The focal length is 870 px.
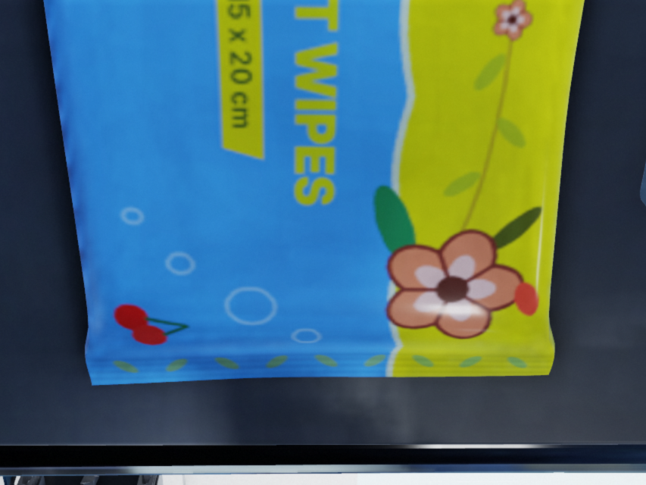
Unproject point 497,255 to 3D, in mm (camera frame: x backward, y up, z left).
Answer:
(-147, -2, -29)

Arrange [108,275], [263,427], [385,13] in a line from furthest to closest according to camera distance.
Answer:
[263,427], [108,275], [385,13]

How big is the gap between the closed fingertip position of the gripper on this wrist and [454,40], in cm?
3.2

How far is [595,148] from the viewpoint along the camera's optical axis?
0.500ft

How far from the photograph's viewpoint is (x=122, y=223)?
0.474 feet

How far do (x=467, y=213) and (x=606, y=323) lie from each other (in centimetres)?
4.7

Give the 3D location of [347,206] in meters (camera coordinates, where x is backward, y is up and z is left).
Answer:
(-0.142, 0.006, -0.004)

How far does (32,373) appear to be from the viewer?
17.4cm

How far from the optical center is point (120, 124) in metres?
0.136

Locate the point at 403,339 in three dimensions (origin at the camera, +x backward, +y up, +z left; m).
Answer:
(-0.158, -0.018, -0.015)

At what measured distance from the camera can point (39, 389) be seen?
17.6cm

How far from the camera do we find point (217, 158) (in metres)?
0.138

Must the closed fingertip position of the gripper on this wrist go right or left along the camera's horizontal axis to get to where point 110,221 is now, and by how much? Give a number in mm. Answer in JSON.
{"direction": "left", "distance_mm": 33}

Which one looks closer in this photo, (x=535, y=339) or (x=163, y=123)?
(x=163, y=123)

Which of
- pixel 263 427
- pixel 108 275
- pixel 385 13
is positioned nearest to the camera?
pixel 385 13

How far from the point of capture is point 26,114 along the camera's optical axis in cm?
14.8

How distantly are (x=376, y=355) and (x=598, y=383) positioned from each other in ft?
0.154

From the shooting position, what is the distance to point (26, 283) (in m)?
0.164

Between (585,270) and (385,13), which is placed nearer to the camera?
(385,13)

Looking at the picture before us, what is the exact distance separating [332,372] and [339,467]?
3.2 cm

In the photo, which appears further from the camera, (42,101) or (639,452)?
(639,452)

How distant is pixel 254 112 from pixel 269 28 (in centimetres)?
1.3

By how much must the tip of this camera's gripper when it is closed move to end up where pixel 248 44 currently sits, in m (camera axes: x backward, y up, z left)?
(-0.021, 0.009, 0.009)

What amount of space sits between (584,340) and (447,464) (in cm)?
4.4

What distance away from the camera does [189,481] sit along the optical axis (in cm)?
97.9

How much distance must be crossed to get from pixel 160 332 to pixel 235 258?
2.2 cm
